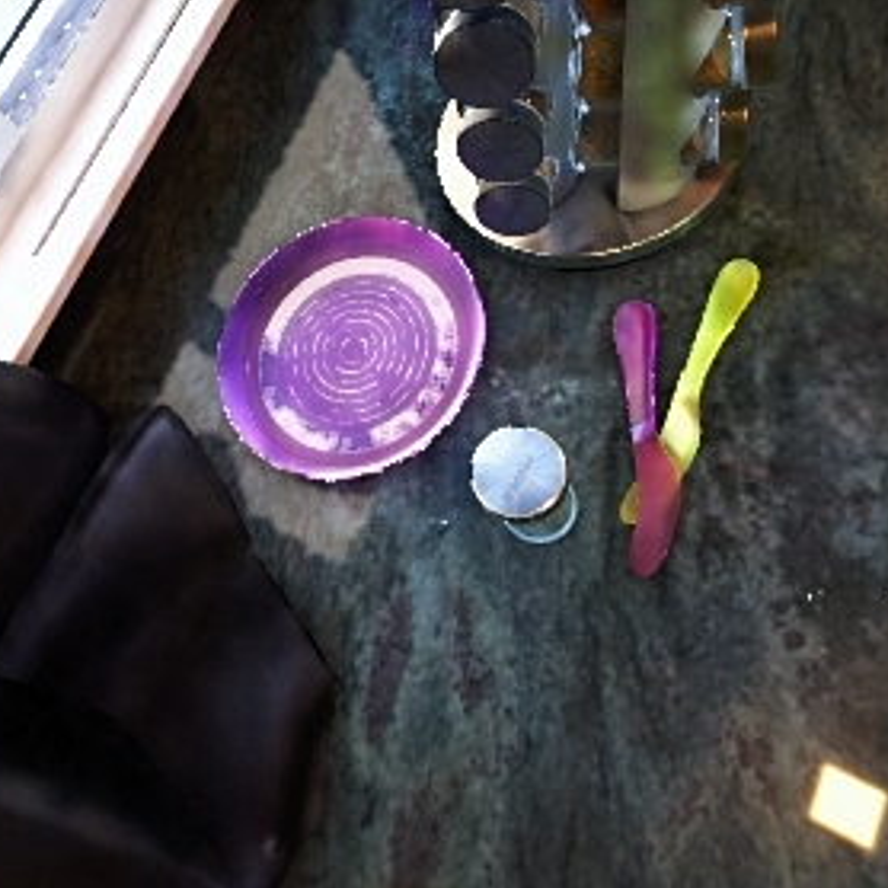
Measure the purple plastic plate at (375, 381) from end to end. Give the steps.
Real size: about 18.5 cm
Edge pixels: (252, 447), (449, 249)
Apparent size = sqrt((449 - 252)^2 + (447 - 249)^2) = 279 px
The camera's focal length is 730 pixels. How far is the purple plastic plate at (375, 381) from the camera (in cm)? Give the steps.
Distance from the camera = focal length * real size / apparent size = 730 * 18.5 / 279 = 48.4 cm
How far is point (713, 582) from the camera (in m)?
0.384
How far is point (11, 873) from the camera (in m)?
0.308
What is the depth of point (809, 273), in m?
0.426
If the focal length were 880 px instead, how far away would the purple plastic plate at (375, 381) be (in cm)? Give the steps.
Distance from the camera = focal length * real size / apparent size = 880 * 18.5 / 279 = 58.4 cm
